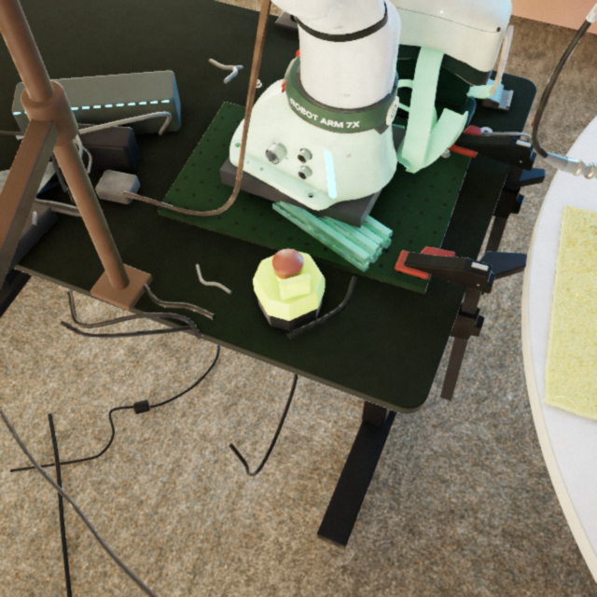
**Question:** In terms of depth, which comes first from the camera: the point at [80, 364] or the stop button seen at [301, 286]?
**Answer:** stop button seen at [301, 286]

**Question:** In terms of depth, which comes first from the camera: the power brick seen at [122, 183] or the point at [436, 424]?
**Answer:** power brick seen at [122, 183]

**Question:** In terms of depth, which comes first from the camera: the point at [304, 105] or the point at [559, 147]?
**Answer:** point at [304, 105]

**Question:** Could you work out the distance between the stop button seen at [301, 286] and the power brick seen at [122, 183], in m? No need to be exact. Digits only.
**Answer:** 0.3

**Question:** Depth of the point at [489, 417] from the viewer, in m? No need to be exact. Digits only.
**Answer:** 1.6

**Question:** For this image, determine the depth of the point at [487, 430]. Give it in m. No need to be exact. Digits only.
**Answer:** 1.6

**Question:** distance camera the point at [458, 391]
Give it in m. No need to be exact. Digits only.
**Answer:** 1.6

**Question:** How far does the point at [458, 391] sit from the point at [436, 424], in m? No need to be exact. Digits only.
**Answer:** 0.1

